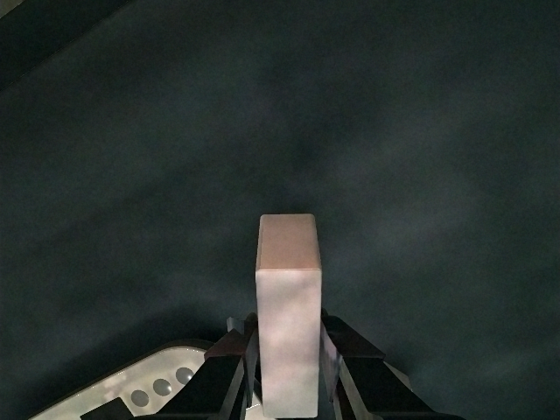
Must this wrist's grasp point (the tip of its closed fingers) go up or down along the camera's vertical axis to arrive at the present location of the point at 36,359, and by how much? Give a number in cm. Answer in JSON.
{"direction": "down", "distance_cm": 4.0}

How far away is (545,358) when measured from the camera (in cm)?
23.3

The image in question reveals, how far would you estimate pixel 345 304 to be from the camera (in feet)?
0.72

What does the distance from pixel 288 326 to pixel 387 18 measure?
116 mm

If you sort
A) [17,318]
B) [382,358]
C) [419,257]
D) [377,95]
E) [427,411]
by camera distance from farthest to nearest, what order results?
[17,318] → [419,257] → [377,95] → [382,358] → [427,411]

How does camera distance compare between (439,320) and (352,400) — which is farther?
(439,320)

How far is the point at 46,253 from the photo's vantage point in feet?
0.68

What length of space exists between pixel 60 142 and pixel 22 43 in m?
0.04

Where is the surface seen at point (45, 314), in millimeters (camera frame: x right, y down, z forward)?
(-122, 54, 225)

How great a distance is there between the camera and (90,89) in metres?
0.17

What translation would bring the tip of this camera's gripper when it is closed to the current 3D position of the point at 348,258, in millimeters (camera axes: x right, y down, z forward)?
(29, -19, 45)

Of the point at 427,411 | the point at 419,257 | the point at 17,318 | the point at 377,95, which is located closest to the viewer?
the point at 427,411

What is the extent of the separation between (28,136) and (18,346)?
4.84 inches

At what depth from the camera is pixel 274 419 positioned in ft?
0.69

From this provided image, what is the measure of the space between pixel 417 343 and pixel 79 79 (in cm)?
20.4

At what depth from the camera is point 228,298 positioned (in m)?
0.22

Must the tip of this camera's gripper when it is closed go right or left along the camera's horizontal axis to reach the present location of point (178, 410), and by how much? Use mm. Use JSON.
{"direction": "left", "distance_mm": 28}

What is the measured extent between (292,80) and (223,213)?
0.07 metres

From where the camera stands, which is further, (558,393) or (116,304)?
(558,393)

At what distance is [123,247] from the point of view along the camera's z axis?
20.5cm

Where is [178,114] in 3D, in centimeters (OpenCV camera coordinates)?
(-4.1, -3.9, 17.6)

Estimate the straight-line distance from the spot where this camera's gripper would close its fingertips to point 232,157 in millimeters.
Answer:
73

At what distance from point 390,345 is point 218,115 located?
0.490ft

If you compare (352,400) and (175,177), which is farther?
(175,177)

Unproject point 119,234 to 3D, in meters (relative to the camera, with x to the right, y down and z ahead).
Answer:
(-0.075, 0.012, 0.202)

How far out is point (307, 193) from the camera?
0.628ft

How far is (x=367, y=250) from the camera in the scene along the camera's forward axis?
204mm
